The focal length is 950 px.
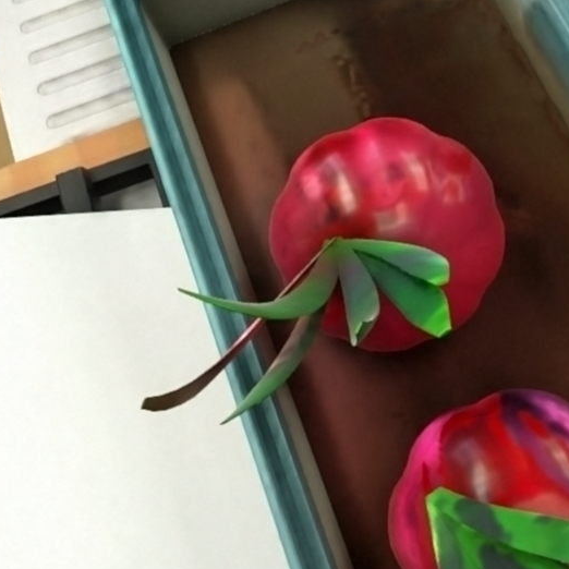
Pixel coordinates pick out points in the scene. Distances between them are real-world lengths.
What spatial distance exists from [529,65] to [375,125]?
62mm

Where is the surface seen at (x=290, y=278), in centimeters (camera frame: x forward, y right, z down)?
(19.1, 0.1, -0.1)

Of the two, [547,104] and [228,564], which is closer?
[547,104]

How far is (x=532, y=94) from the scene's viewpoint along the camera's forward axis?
0.225 meters

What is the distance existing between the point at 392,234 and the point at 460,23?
0.084 m

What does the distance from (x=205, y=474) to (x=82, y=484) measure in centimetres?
3.9

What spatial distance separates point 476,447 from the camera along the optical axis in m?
0.161

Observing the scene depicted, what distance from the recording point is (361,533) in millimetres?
193

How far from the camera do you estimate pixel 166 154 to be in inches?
8.04

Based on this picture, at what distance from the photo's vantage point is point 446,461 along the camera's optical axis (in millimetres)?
163

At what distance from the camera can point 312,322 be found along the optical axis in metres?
0.165

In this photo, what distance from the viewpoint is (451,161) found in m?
0.184

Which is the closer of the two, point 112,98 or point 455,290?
point 455,290

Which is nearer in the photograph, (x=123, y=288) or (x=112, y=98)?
(x=123, y=288)

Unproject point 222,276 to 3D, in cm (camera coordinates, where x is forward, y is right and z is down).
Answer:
(19.4, -1.3, -0.2)

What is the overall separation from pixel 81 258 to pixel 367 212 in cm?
17.4

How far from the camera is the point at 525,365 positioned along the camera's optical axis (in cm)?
20.1
